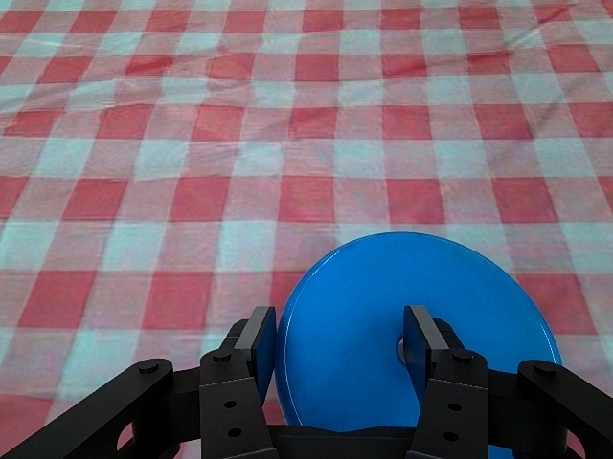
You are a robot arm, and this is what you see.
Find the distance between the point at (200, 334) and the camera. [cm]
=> 19.7 cm
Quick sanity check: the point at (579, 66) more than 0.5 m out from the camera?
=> no
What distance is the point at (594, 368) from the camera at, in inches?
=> 7.3 in
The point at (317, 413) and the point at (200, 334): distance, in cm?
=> 7.9 cm
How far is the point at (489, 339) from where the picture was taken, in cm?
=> 15.5 cm
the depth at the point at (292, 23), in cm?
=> 32.6 cm
